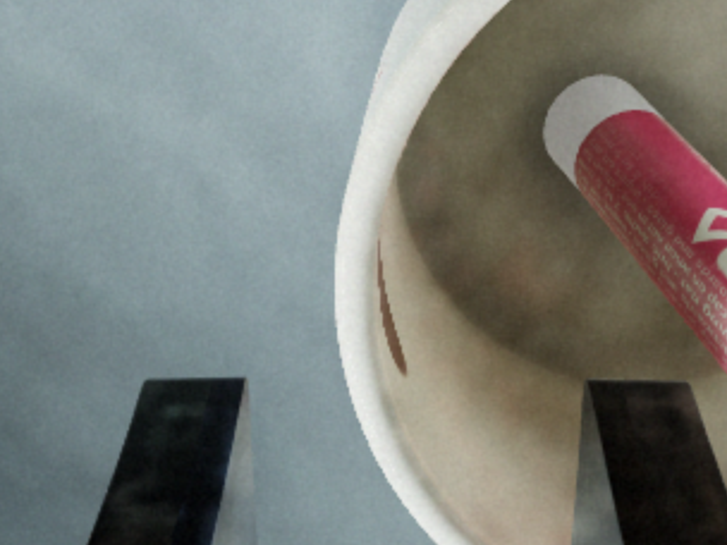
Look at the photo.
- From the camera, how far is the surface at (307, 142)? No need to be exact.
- 23cm.
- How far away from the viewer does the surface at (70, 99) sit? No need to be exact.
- 23cm.
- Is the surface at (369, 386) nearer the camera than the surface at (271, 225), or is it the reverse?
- The surface at (369, 386).
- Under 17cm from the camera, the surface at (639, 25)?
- No.
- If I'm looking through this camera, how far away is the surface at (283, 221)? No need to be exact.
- 23cm.
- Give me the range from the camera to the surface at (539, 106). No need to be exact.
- 22cm.
